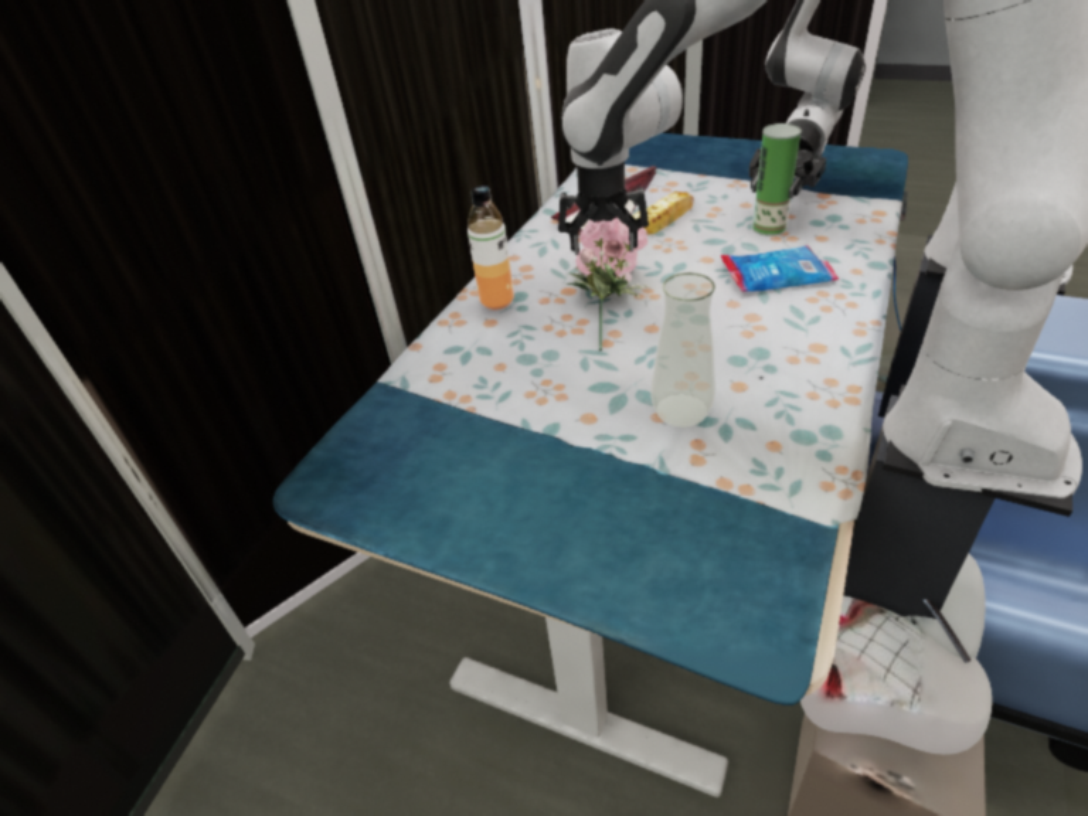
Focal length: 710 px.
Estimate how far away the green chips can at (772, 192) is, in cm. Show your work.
Physical size ≈ 20.4 cm
Opposite edges: (766, 236), (783, 123)
Size in the image = √((783 − 766)² + (236 − 123)²) = 114 px
Depth = focal length × physical size / size in the image = 710 × 20.4 / 114 = 127.1 cm
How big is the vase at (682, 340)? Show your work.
Physical size ≈ 21.0 cm
Opposite edges: (682, 273), (682, 426)
Size in the image = 426 − 273 = 153 px
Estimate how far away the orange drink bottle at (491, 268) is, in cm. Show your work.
Physical size ≈ 18.5 cm
Opposite edges: (482, 207), (498, 309)
Size in the image = √((498 − 482)² + (309 − 207)²) = 103 px
Depth = focal length × physical size / size in the image = 710 × 18.5 / 103 = 127.5 cm
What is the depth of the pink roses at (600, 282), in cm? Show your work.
Physical size ≈ 12.6 cm
Opposite edges: (570, 273), (637, 293)
Size in the image = √((637 − 570)² + (293 − 273)²) = 70 px
Depth = focal length × physical size / size in the image = 710 × 12.6 / 70 = 127.8 cm
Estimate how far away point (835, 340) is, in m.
1.114
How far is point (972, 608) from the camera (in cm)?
106.3
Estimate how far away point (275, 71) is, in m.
1.130
